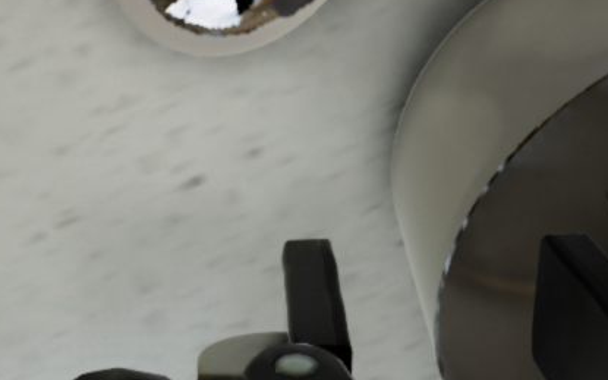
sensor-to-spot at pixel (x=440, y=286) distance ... 16.6 centimetres
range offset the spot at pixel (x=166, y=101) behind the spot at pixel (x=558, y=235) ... 2.5 centimetres
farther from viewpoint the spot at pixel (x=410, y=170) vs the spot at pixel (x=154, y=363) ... The spot at pixel (x=154, y=363)
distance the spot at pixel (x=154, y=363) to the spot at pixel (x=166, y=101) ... 5.9 centimetres
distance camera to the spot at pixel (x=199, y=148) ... 19.8 centimetres
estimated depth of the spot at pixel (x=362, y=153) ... 20.5 centimetres
